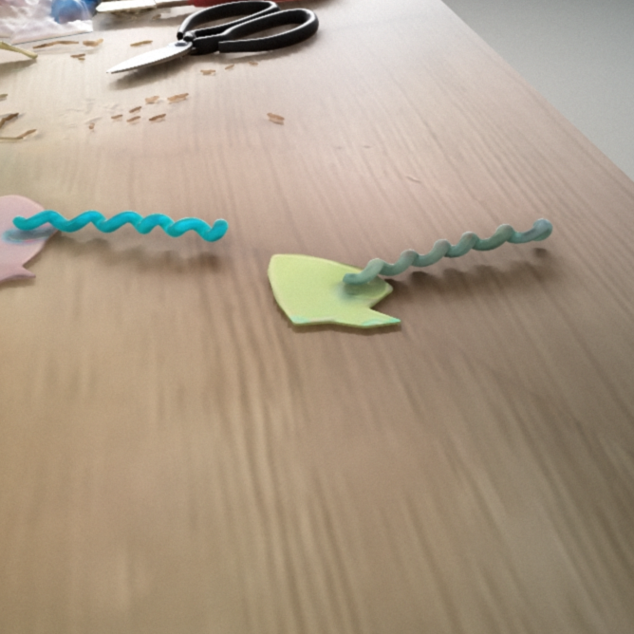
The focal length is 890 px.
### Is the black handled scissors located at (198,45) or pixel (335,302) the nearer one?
The closer one is pixel (335,302).

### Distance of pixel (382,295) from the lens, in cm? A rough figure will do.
Around 33 cm.

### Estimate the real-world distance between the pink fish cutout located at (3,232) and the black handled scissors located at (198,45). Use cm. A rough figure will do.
Around 23 cm.

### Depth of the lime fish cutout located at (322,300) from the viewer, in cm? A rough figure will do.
33 cm.

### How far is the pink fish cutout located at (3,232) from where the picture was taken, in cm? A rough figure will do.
38 cm from the camera.

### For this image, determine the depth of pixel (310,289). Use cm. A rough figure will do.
Close to 34 cm.

